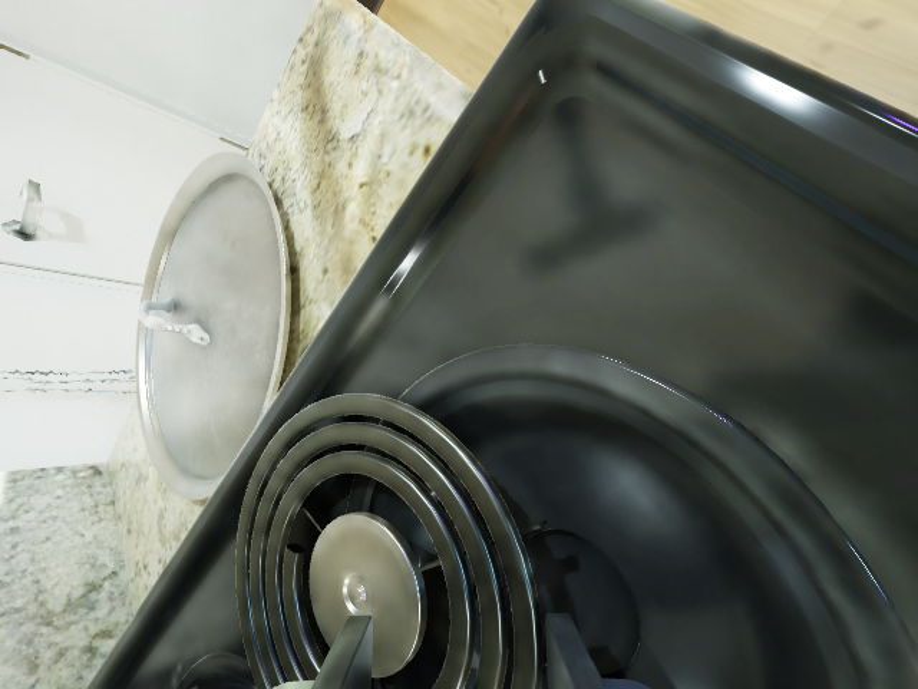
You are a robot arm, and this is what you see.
gripper advance to level with the silver lid near 210,259 ... 24.5 cm
fingertip move to the burner near 367,569 ... 3.4 cm left, then 0.9 cm up, then 3.0 cm forward
alignment offset from the gripper axis to the silver lid near 210,259 ... 22.0 cm left, then 18.7 cm up
left or right from the jaws to the spot at pixel 412,368 ... Left
L/R offset from the fingertips to the spot at pixel 297,665 ... 6.5 cm left
the spot at pixel 637,645 offset from fingertips ... 6.0 cm right, then 0.9 cm down, then 1.4 cm forward
Image up/down needed from the tool axis for the spot at pixel 412,368 ... Up
gripper-frame vertical shift to the spot at pixel 297,665 ... 3.6 cm down
